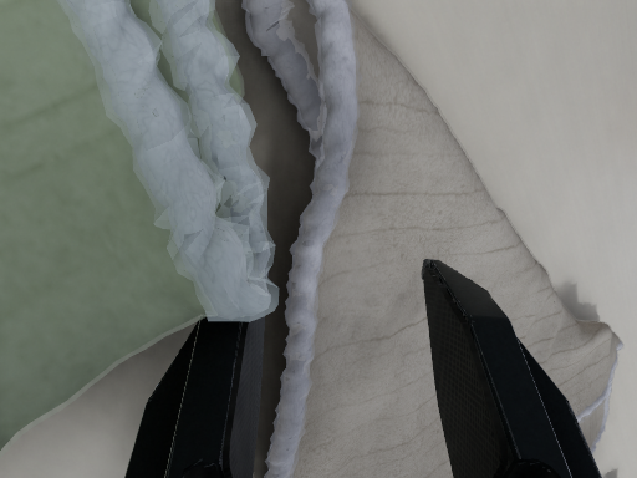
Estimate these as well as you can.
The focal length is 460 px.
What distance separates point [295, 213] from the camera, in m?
Its depth is about 0.138 meters.
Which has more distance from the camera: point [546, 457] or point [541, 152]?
Point [541, 152] is further.
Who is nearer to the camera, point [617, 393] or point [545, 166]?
Point [545, 166], by the look of it.
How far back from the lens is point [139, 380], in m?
Point [139, 380] sits about 0.116 meters away.
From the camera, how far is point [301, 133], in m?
Close to 0.133 meters.
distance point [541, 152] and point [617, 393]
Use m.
Around 0.370 meters.
